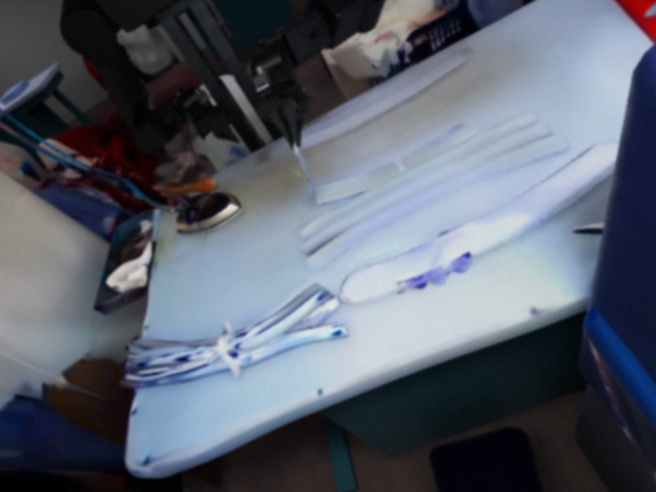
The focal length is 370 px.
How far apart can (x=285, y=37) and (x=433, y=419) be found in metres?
0.940

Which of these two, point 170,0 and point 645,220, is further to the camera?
point 170,0

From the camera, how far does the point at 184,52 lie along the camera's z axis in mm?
1051

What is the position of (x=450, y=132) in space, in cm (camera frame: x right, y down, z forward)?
(24.7, -23.4, 77.2)

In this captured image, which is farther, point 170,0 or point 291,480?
point 291,480

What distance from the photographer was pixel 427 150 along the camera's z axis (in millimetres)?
767

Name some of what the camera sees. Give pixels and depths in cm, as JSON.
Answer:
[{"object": "dark teal tray", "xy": [106, 303], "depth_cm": 89.4}, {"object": "white fabric strip", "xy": [378, 178], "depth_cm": 77.6}]

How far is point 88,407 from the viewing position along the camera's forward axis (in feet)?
3.672

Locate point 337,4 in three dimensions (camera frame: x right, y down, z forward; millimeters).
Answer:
(17, -498, 755)

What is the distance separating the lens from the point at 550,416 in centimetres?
107.5

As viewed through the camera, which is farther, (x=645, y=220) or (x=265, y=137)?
(x=265, y=137)

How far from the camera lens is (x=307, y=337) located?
0.603 m

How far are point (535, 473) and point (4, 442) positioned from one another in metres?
1.424

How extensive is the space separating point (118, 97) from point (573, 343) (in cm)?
129.0

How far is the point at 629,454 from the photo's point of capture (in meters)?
0.662

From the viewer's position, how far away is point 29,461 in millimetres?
1154

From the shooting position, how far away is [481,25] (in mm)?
1855

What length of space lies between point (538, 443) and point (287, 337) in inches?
33.70
